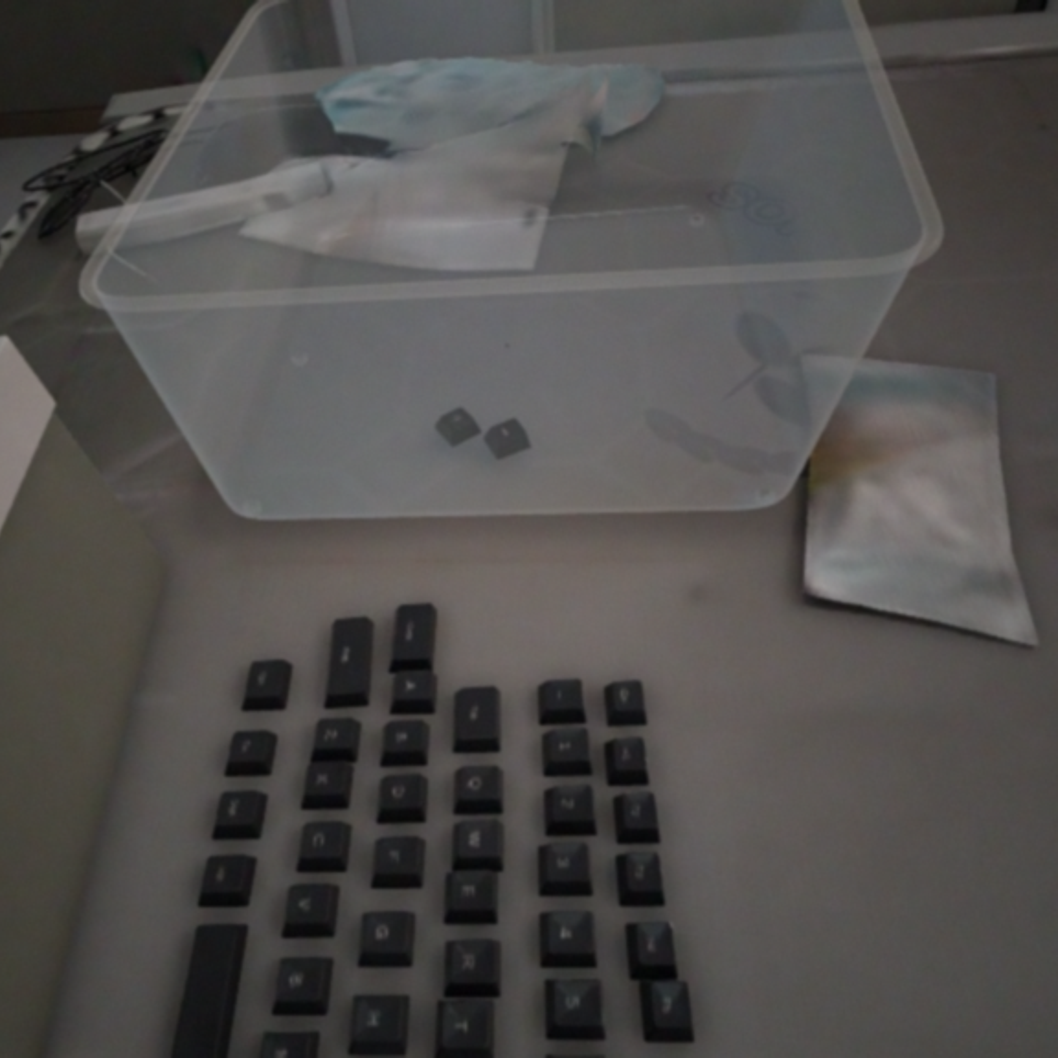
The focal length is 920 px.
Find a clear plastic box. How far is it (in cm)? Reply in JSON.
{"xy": [456, 210], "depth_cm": 56.5}
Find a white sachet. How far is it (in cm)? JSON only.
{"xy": [891, 537], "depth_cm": 37.1}
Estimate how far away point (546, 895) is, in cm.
30.1
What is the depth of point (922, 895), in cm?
29.0
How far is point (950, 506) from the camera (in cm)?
38.2
